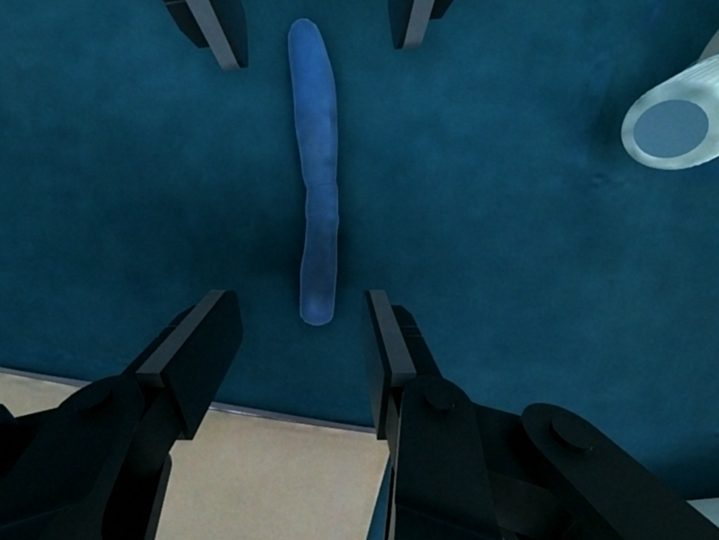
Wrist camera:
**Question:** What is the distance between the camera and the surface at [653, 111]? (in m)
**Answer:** 0.10

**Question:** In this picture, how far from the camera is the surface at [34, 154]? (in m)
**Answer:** 0.10

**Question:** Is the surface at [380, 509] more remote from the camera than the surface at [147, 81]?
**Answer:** yes

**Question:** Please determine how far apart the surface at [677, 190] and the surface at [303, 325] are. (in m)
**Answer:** 0.18

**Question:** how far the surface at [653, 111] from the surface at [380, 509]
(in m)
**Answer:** 0.22

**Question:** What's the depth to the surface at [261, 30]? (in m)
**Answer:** 0.10

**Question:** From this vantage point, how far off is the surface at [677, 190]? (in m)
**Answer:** 0.14

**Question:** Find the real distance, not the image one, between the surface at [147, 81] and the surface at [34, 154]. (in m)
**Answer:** 0.06

